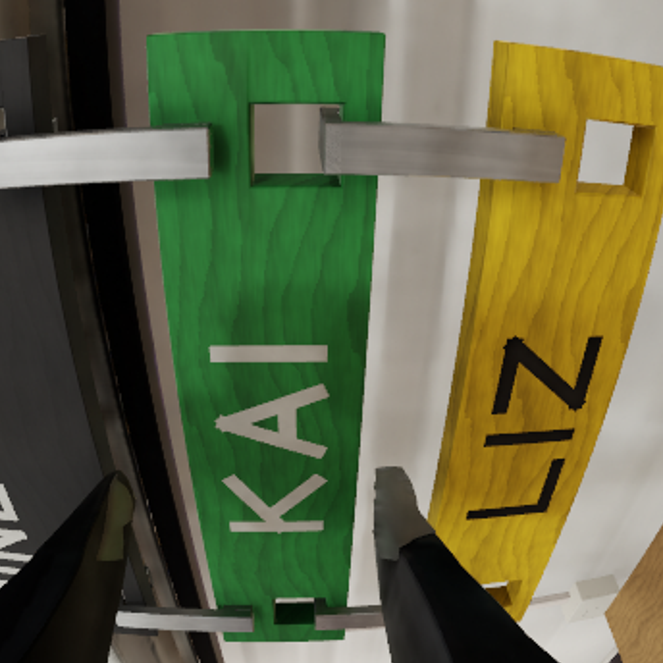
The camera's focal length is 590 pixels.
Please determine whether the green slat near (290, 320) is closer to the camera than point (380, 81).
No.
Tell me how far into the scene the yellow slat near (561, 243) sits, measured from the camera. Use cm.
10.1
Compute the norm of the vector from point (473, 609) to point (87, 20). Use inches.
6.5
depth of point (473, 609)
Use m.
0.073
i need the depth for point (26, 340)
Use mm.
104
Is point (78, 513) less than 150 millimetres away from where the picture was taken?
Yes.
